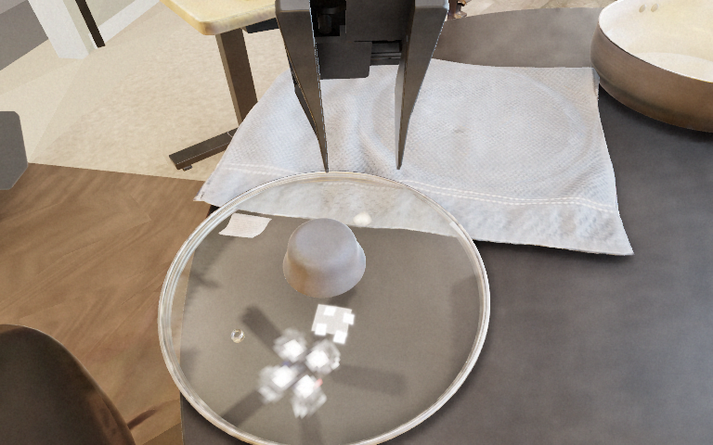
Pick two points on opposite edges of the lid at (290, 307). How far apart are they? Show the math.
Actual span ≈ 26.0 cm
Edges: (157, 307), (489, 307)
Span in pixels = 489 − 157 = 332 px
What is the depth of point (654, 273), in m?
0.370
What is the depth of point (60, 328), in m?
1.190
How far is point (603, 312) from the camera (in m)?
0.345
